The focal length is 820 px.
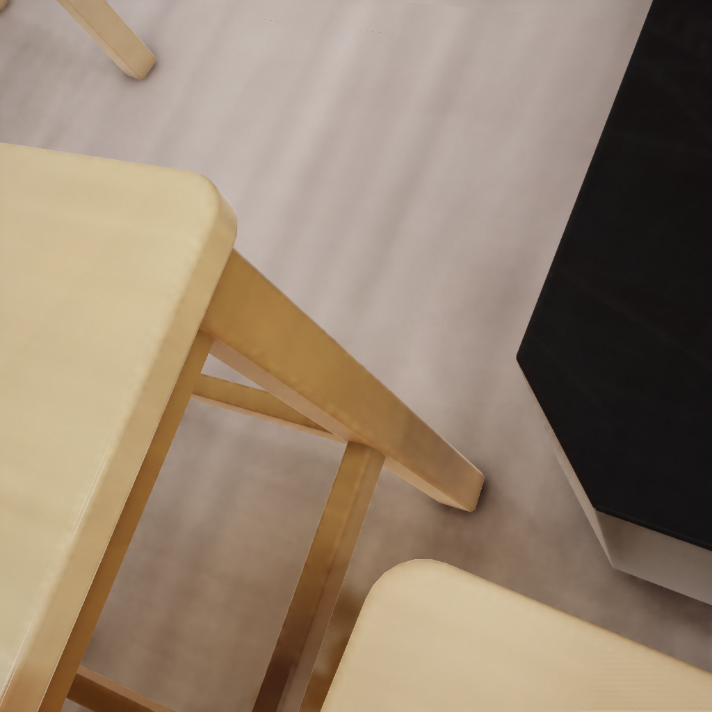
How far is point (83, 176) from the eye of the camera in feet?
0.951

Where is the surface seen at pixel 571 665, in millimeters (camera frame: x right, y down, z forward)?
(48, 69, 184)

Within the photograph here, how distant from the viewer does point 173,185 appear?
0.275 meters

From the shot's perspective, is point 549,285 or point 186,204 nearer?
point 186,204

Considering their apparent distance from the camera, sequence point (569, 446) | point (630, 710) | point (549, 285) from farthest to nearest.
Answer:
point (549, 285) → point (569, 446) → point (630, 710)

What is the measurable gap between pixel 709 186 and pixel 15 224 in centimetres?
33.4

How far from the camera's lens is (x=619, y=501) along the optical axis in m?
0.384

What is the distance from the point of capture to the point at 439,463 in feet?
1.796

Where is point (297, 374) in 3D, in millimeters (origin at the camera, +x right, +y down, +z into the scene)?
(-25, 8, 357)

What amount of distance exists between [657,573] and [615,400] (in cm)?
16.6

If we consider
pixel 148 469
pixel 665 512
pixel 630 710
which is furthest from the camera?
pixel 665 512

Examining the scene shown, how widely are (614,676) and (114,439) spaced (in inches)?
6.00

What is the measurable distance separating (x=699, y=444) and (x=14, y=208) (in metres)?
0.309

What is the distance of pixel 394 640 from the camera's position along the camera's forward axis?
0.652ft

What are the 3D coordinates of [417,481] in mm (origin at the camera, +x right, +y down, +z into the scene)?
(42, 85, 560)

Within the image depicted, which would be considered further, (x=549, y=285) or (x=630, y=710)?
(x=549, y=285)

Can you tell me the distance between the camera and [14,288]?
281 millimetres

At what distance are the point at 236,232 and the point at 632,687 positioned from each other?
18.3cm

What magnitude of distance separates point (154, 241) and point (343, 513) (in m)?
0.231

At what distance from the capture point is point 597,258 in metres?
0.431

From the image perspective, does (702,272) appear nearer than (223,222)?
No

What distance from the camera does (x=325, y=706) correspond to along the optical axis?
0.653ft

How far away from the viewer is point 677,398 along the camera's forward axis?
39.3 centimetres
